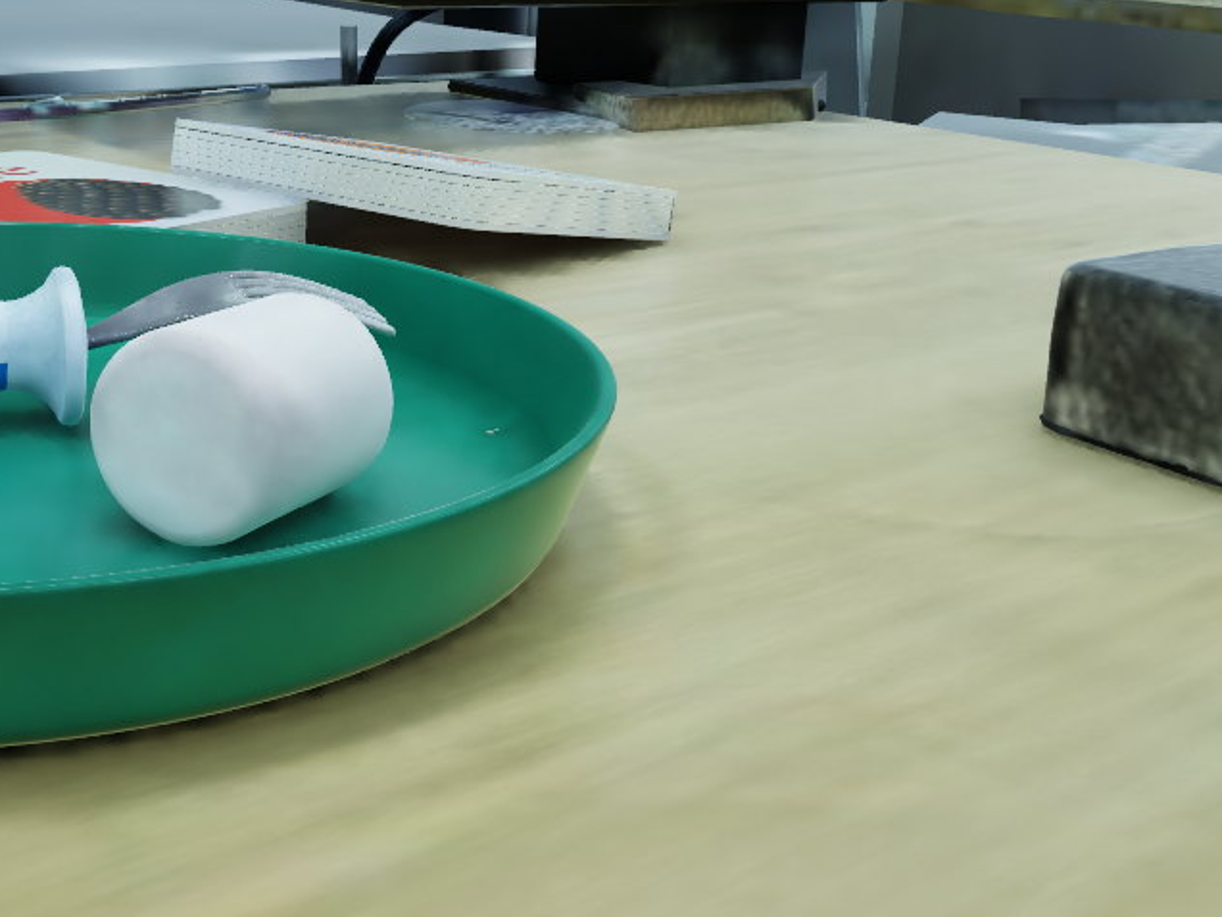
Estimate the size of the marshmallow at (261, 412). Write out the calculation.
Real span ≈ 4.0 cm
Opposite edges: (98, 467), (388, 370)
Apparent span = √((388 - 98)² + (467 - 370)²) = 306 px
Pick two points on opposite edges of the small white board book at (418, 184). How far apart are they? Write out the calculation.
Real span ≈ 12.7 cm
Opposite edges: (173, 145), (670, 225)
Apparent span = √((670 - 173)² + (225 - 145)²) = 503 px
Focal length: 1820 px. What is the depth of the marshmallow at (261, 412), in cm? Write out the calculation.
Depth = focal length · real span / apparent span = 1820 · 4.0 / 306 = 23.8 cm
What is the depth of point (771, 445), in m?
0.304
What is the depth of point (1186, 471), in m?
0.294
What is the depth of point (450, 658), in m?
0.216
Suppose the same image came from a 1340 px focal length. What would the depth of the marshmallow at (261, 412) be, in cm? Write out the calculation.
Depth = focal length · real span / apparent span = 1340 · 4.0 / 306 = 17.5 cm
